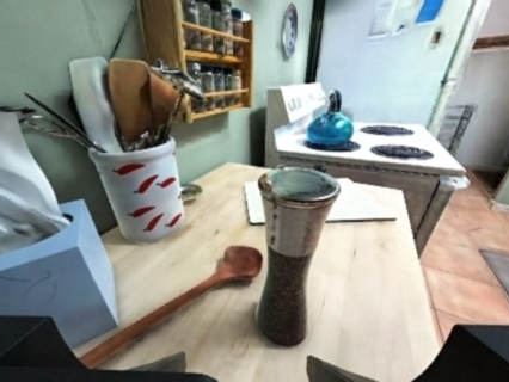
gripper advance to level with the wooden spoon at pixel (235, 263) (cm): 19.3
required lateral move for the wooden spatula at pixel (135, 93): left
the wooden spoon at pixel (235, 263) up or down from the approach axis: down
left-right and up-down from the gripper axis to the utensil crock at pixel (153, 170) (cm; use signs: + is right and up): (-14.9, 9.4)
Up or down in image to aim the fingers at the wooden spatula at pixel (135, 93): up
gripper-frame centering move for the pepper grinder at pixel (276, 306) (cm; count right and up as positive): (3.4, -3.3)
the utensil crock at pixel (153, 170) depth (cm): 34.1
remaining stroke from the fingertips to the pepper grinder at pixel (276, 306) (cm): 8.5
